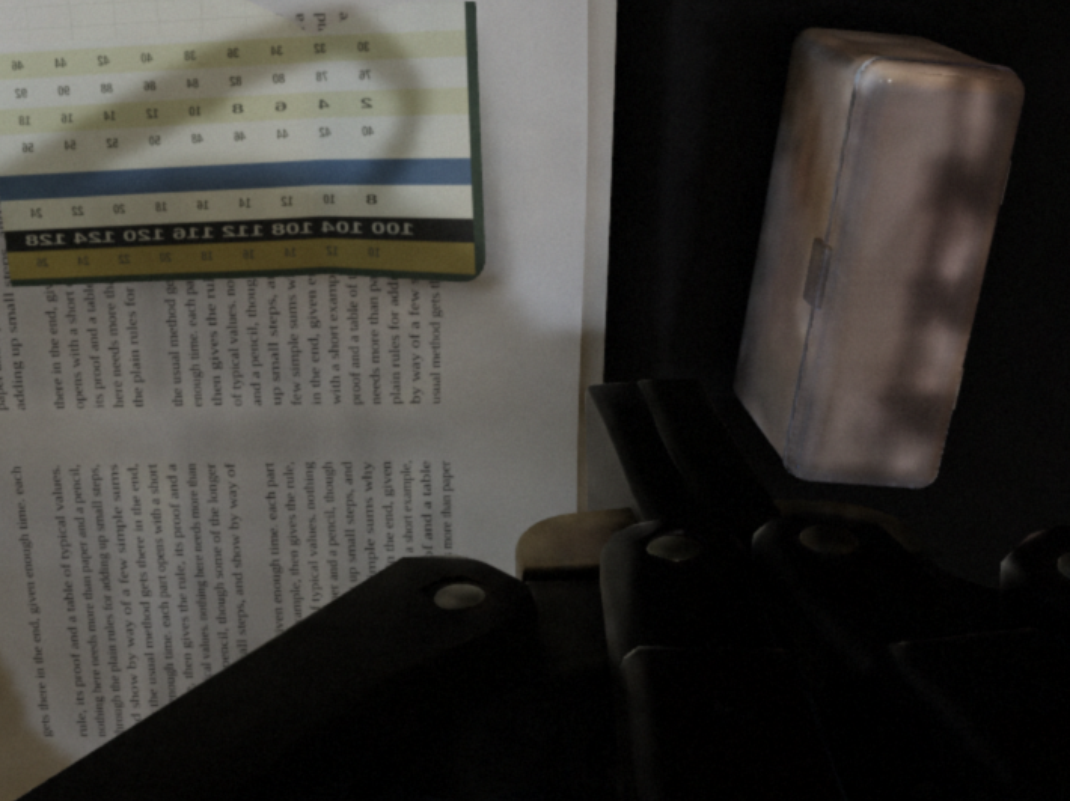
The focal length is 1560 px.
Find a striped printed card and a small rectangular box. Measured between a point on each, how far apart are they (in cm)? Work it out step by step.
Striped printed card: at (106, 106), depth ≈ 30.9 cm
Small rectangular box: at (826, 380), depth ≈ 28.5 cm
Difference across the image ≈ 14.5 cm
Depth difference = 30.9 − 28.5 = 2.4 cm
Total distance = √(difference across the image² + depth difference²) = √(14.5² + 2.4²) = 14.7 cm
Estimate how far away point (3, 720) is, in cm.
35.5
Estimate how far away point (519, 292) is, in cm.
31.6
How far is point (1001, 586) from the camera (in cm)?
12.3
